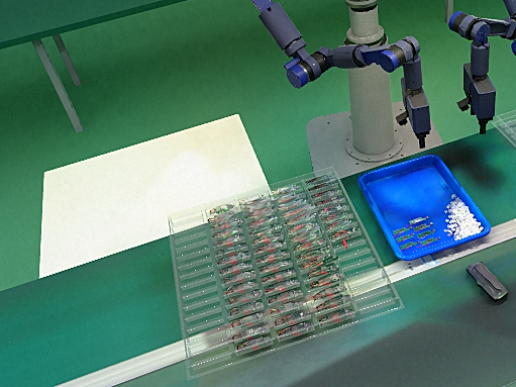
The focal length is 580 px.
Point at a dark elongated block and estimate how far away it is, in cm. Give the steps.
Pixel: (482, 276)
Endpoints: (471, 265), (502, 298)
Apparent size = √((502 − 471)² + (298 − 265)²) = 45 px
Actual size ≈ 10.5 cm
Depth = focal length × actual size ÷ apparent size = 580 × 10.5 ÷ 45 = 135.3 cm
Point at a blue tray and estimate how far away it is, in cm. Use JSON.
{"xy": [394, 205], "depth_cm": 158.3}
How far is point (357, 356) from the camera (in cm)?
126.5
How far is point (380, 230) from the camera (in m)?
1.524
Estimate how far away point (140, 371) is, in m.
1.298
